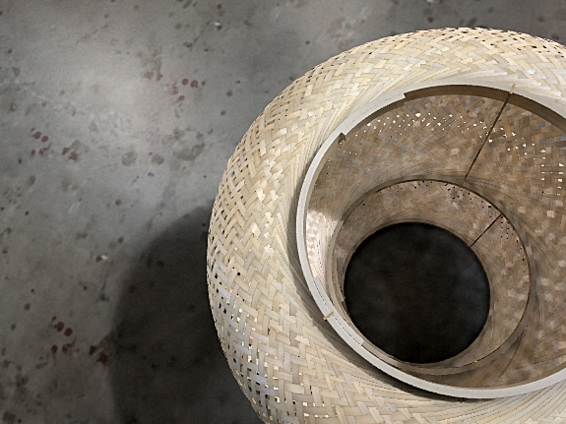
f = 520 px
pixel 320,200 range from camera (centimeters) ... 63.1
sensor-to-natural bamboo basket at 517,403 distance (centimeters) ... 36.1
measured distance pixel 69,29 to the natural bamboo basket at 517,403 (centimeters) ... 103.7
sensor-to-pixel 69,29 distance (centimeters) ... 103.9
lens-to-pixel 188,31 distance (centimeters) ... 99.3
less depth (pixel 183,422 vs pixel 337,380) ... pixel 337,380
